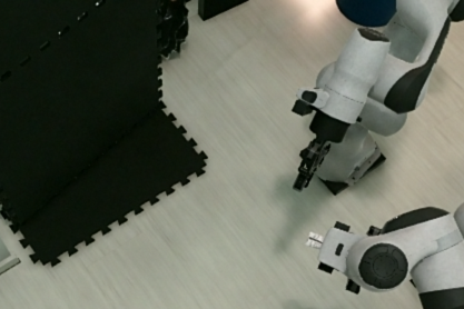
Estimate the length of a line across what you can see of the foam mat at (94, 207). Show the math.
Actual size ≈ 59.7 cm
Edges: (32, 259), (186, 133)
Size in pixels = sqrt((186 - 32)^2 + (259 - 133)^2) = 199 px
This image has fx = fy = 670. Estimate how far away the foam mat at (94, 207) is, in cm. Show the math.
Distance from the camera = focal length * actual size / size in pixels = 670 * 59.7 / 199 = 201.0 cm
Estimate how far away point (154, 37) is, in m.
1.79
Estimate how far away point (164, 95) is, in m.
2.13
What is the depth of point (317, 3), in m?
2.32
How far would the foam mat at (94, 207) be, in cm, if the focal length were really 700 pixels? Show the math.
Distance from the camera = focal length * actual size / size in pixels = 700 * 59.7 / 199 = 210.0 cm
